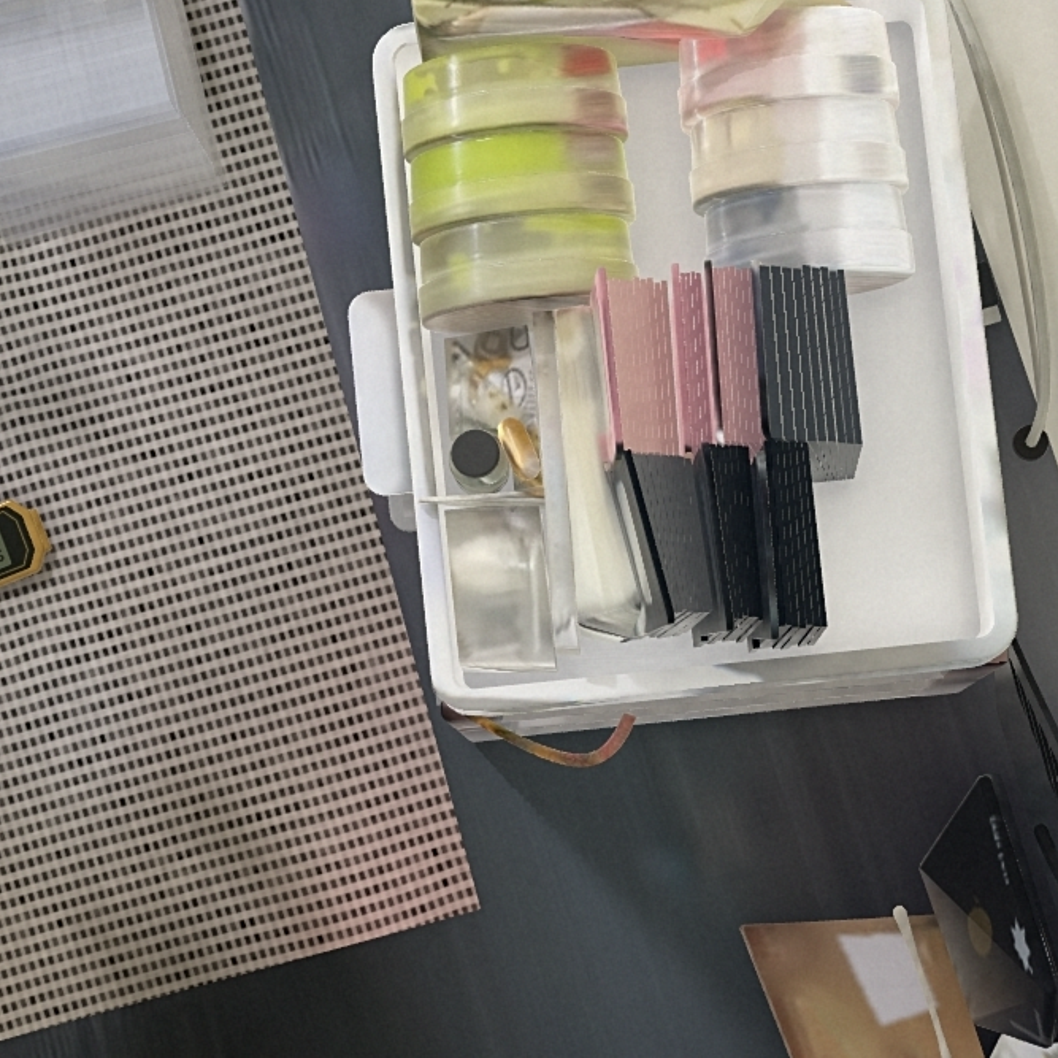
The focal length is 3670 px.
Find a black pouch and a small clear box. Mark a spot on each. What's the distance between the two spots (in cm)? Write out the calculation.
Black pouch: at (977, 906), depth ≈ 133.3 cm
Small clear box: at (505, 538), depth ≈ 125.0 cm
Difference across the image ≈ 21.8 cm
Depth difference = 133.3 - 125.0 = 8.3 cm
Distance = √(difference across the image² + depth difference²) = √(21.8² + 8.3²) = 23.3 cm
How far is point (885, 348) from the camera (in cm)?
129.4
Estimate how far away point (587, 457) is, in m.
1.215
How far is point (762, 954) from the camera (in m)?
1.401
